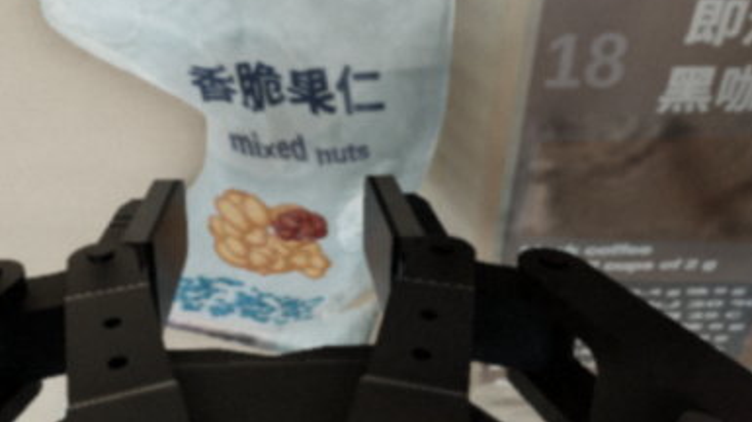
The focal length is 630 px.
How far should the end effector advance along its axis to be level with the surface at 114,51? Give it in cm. Roughly 2.1 cm ahead of the tips.
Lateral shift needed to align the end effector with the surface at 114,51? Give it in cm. I'd say 4.2 cm to the left.
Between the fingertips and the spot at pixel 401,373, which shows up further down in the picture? The spot at pixel 401,373 is further down in the picture.
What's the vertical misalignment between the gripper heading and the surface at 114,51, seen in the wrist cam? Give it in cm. About 3.9 cm up.
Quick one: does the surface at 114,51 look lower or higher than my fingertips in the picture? In the picture, the surface at 114,51 appears higher than the fingertips.
